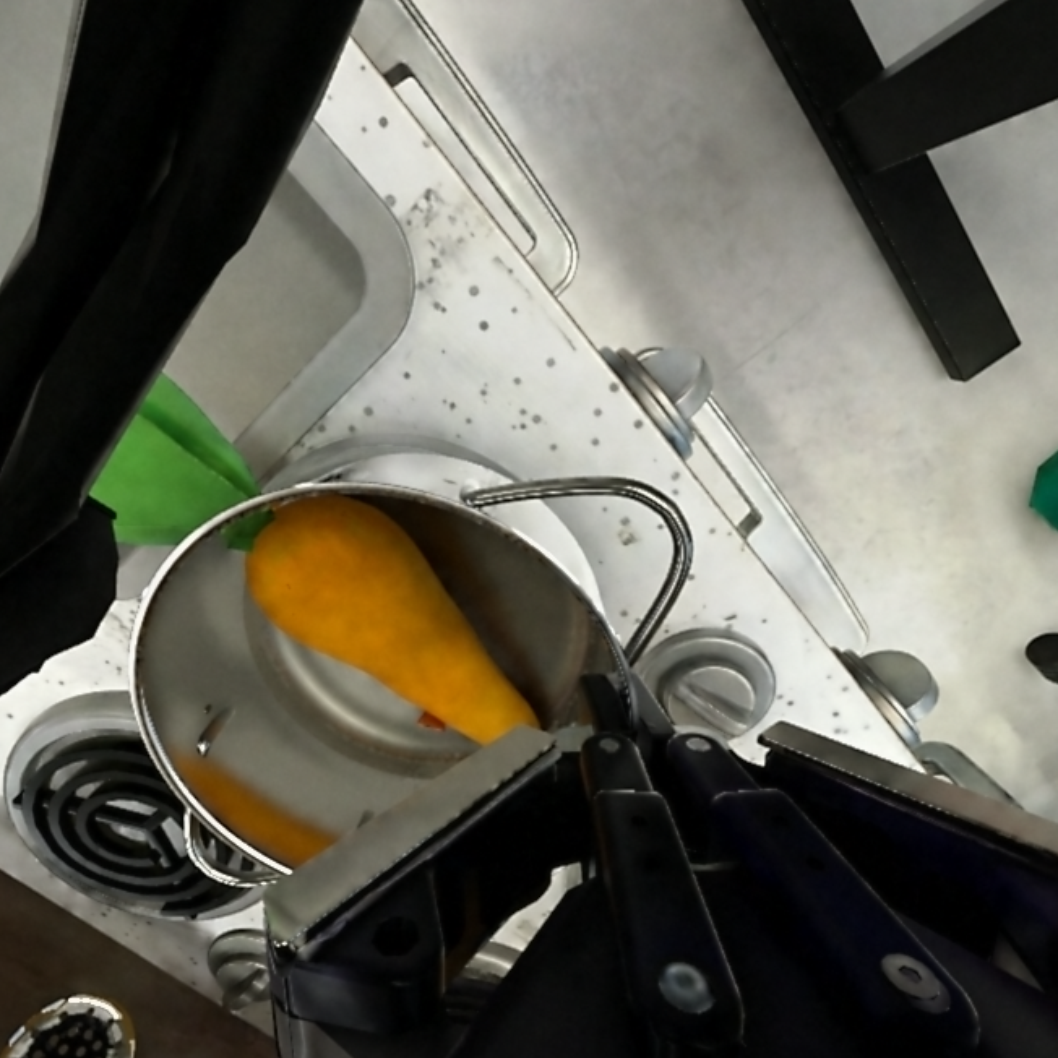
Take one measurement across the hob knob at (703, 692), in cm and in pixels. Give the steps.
Real size: about 3.4 cm
Opposite edges: (666, 683), (754, 705)
Size in pixels = sqrt((754 - 666)^2 + (705 - 683)^2) = 91 px
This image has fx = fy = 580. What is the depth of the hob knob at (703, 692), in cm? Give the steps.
Depth = focal length * real size / size in pixels = 580 * 3.4 / 91 = 21.7 cm
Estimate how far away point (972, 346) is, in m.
0.66
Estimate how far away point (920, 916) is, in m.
0.10
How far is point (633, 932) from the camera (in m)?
0.07
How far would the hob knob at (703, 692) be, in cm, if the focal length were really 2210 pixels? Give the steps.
Depth = focal length * real size / size in pixels = 2210 * 3.4 / 91 = 82.6 cm
